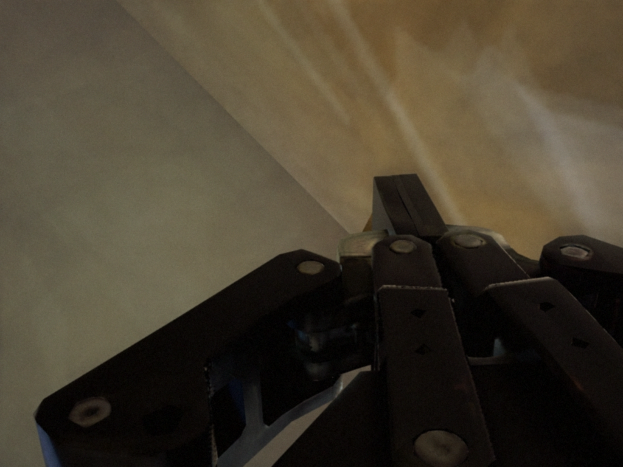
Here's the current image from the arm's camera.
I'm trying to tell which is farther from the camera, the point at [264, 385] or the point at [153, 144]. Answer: The point at [153, 144].
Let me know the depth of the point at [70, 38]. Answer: 25.6 centimetres.
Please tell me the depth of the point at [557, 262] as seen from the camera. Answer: 12.2 centimetres.
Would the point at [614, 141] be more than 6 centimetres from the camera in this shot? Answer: Yes.
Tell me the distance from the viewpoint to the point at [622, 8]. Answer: 11.8 centimetres.
